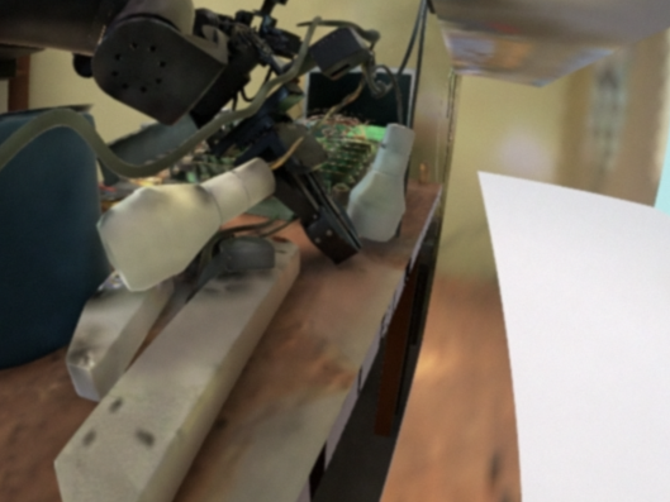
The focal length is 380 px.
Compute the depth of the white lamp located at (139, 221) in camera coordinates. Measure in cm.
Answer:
About 22.0 centimetres
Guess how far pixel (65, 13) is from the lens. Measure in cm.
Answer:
About 20.7 centimetres
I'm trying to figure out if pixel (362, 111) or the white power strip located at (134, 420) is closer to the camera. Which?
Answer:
The white power strip located at (134, 420)
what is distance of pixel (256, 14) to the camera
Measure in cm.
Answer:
About 67.6 centimetres
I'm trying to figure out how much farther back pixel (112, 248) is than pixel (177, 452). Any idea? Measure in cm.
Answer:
About 8.2 centimetres
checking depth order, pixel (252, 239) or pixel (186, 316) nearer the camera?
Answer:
Pixel (186, 316)
